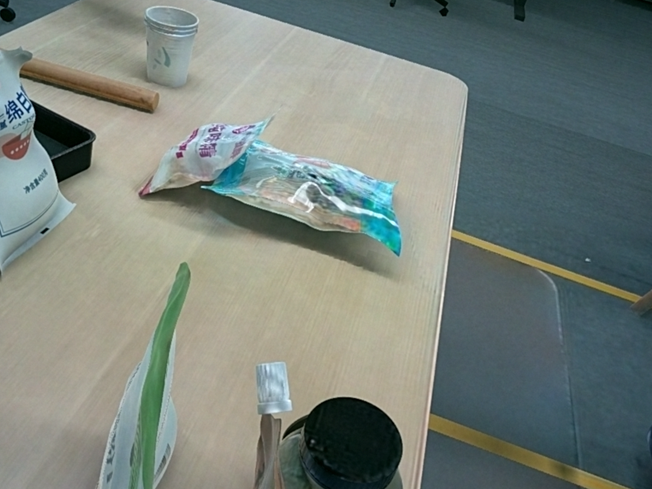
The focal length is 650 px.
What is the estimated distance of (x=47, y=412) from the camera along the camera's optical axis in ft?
1.590

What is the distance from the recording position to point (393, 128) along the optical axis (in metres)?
1.007

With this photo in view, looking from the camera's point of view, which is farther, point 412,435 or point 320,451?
point 412,435

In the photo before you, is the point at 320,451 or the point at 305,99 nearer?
the point at 320,451

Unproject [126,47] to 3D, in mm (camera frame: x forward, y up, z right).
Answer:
(1020, 308, -312)

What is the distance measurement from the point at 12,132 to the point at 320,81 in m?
0.610

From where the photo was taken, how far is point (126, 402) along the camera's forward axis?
0.367 m

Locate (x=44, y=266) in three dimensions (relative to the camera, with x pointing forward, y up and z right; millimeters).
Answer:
(604, -20, -259)

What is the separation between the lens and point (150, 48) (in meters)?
0.915

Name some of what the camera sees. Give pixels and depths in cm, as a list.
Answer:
- white corn starch bag (150, 457): 30.7 cm
- teal snack bag (301, 187): 70.0 cm
- cup (154, 14): 92.7 cm
- wooden rolling pin (82, 76): 86.0 cm

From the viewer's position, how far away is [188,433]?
1.632 ft

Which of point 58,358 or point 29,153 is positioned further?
point 29,153

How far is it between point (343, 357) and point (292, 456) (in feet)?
0.599

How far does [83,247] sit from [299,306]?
217 millimetres

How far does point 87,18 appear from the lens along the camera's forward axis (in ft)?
3.529

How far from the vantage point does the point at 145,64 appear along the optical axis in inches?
38.89

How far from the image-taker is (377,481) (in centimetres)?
38.9

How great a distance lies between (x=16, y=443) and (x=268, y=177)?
35.9cm
